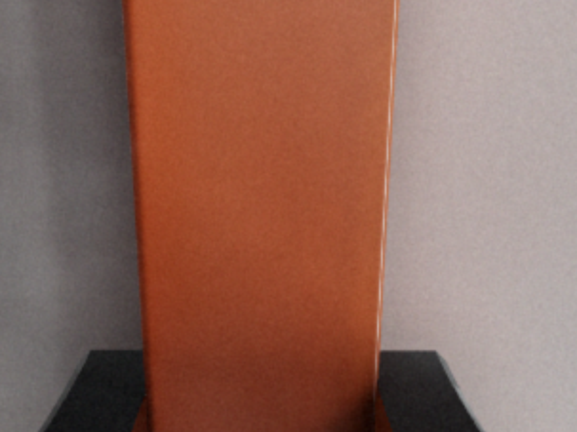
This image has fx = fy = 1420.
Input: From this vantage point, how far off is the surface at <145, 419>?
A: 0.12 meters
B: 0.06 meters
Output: A
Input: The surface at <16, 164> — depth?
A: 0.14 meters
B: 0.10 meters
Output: A
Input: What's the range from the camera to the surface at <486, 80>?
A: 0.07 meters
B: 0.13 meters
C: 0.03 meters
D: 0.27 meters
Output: B
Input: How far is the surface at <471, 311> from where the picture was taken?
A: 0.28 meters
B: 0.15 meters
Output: B
